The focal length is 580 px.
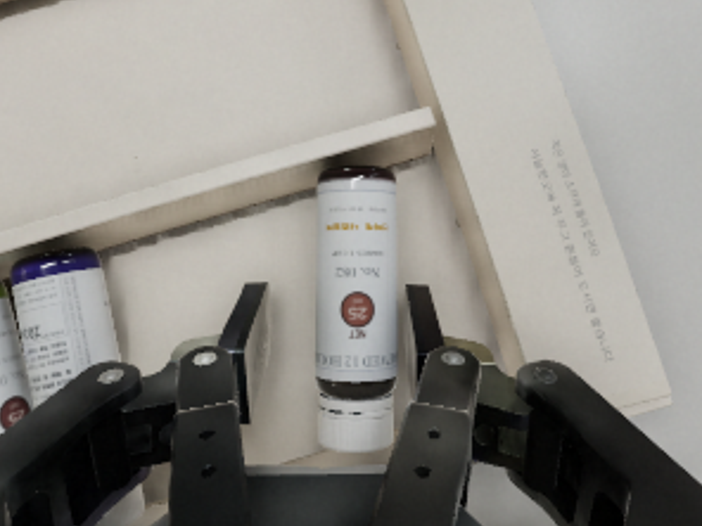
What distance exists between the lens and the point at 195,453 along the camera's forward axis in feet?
0.334

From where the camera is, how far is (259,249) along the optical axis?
0.611 feet

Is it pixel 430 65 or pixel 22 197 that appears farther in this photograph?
pixel 22 197

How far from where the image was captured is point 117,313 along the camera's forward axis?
0.187 meters

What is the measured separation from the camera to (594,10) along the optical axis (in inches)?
7.30

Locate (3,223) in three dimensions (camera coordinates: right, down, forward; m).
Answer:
(-0.111, -0.014, 0.188)

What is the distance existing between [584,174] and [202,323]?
0.122 m

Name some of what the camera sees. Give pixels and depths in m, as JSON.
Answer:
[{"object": "white bottle", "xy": [371, 332], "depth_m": 0.161}]

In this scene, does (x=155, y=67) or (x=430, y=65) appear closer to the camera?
(x=430, y=65)

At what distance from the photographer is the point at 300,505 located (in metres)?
0.101

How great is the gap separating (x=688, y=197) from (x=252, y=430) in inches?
6.19

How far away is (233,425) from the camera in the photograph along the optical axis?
0.108 metres

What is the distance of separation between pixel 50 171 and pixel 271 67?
0.258 ft

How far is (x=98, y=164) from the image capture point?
0.614 feet

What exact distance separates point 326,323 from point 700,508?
95 millimetres

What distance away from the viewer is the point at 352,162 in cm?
17.2

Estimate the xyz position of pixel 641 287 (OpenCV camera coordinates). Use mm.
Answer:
(93, 7, 185)
